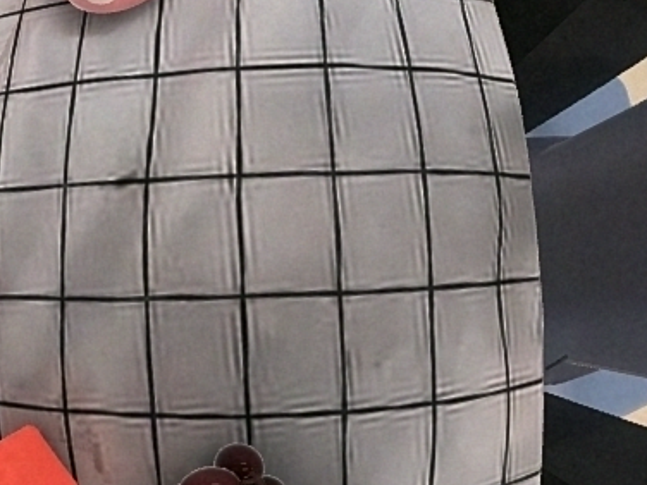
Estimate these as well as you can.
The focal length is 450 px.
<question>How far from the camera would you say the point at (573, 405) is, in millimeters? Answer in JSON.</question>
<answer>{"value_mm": 486}</answer>
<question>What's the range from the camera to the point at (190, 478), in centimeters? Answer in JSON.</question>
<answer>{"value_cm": 13.2}</answer>
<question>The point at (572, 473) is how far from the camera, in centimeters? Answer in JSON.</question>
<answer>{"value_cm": 32.0}</answer>
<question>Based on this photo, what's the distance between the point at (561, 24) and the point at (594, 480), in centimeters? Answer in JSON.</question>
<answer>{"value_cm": 36.3}</answer>
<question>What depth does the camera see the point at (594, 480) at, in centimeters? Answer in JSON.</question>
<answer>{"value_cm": 29.6}</answer>
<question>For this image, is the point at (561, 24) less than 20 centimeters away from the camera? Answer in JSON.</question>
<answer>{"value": false}</answer>
